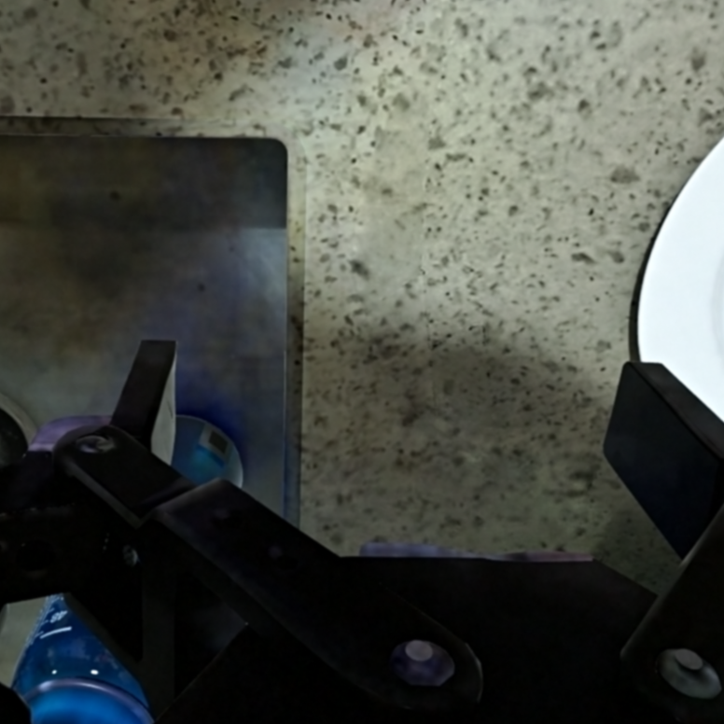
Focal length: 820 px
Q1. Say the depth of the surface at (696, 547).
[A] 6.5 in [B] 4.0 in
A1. B

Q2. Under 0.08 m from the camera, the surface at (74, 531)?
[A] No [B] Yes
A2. A

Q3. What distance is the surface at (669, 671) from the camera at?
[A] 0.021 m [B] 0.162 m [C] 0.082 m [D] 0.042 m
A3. C

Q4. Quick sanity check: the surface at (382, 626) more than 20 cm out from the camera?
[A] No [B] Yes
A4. A

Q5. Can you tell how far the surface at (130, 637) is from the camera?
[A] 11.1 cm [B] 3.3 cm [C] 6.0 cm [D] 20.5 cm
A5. A

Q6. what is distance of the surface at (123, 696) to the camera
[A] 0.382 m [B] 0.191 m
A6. A

